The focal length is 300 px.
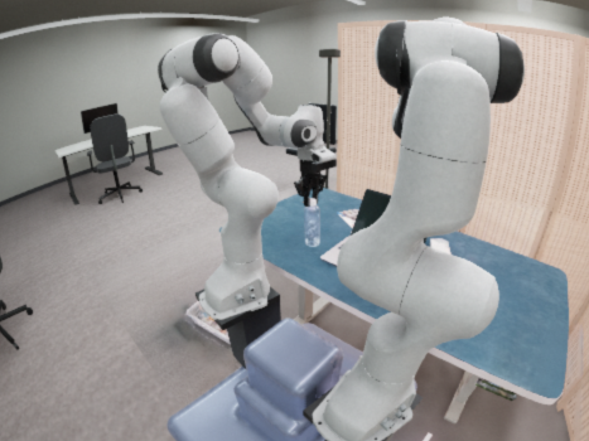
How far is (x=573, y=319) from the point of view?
46.67 inches

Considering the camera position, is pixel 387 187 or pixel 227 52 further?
pixel 387 187

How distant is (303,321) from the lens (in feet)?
5.475

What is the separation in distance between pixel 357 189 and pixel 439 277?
1814mm

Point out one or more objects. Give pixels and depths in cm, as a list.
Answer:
- clear plastic bottle (313, 221): 105.7 cm

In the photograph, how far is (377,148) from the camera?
6.173ft

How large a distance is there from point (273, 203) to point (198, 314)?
4.342 ft

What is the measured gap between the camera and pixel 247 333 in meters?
0.865

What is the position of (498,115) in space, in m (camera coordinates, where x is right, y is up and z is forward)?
(1.061, 0.546, 1.232)

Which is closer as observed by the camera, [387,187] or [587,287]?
[587,287]

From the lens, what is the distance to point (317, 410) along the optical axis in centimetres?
53.2

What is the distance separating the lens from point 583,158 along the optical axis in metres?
0.927

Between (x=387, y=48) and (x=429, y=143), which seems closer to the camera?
(x=429, y=143)

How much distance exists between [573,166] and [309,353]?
4.774ft

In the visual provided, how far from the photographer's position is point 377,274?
385 mm

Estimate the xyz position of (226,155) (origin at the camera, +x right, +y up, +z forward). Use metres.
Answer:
(-0.149, 0.142, 0.630)

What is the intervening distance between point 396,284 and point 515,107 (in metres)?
1.402

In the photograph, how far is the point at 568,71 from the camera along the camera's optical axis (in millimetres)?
834
